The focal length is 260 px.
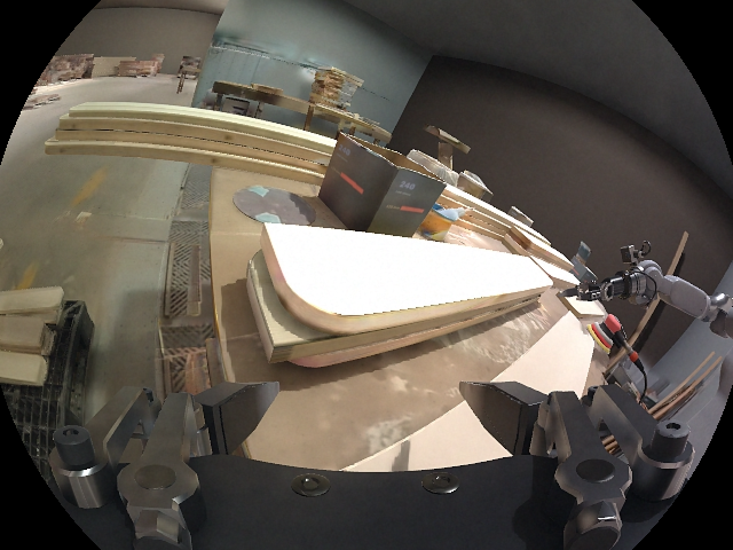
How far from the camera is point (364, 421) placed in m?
0.161

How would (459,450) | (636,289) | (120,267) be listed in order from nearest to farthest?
1. (459,450)
2. (636,289)
3. (120,267)

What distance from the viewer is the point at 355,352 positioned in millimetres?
189

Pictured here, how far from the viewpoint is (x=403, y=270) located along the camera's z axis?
222mm

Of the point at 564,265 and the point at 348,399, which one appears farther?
the point at 564,265

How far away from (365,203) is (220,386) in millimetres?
297

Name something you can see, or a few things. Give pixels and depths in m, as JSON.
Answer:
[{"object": "grey sanding disc", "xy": [273, 205], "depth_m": 0.332}, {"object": "dark cardboard box", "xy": [355, 177], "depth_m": 0.346}, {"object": "long board", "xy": [166, 154], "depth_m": 0.308}, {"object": "wooden board", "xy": [288, 346], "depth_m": 0.141}]

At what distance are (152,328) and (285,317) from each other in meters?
1.039

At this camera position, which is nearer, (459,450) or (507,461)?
(507,461)

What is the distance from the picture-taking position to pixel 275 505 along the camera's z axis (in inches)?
0.94

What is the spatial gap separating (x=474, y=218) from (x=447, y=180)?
173mm

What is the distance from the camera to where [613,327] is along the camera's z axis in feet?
1.718

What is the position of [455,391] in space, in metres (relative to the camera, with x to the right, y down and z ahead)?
(0.081, 0.106, 0.216)

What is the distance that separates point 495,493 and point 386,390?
174 mm

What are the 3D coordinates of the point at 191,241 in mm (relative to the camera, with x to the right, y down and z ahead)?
(-969, -187, 1232)

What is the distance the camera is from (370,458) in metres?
0.106

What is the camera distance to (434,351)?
9.78 inches

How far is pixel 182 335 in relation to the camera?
2.735 ft
